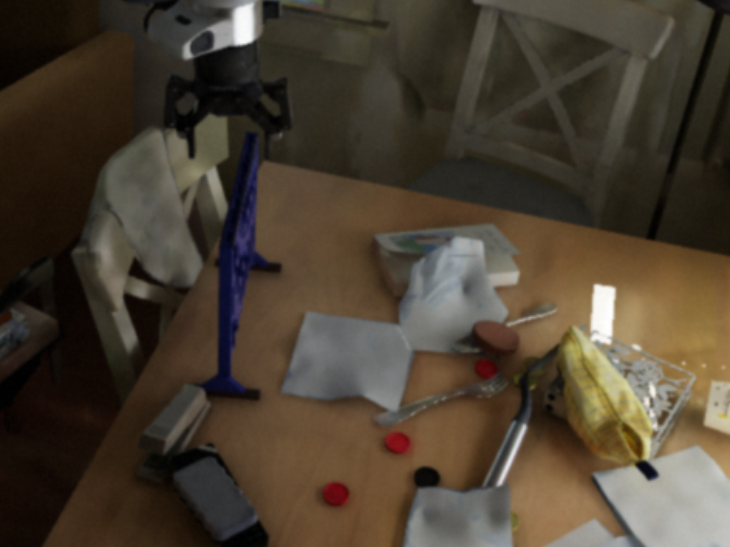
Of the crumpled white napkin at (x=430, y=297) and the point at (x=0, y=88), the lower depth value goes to the crumpled white napkin at (x=430, y=297).
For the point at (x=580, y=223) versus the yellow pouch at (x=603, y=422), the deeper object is the point at (x=580, y=223).
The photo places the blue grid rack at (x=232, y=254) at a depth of 4.3 ft.
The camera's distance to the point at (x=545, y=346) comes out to 5.2 ft.
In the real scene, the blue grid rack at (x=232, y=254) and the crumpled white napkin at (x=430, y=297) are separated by 1.3 ft, point to point.
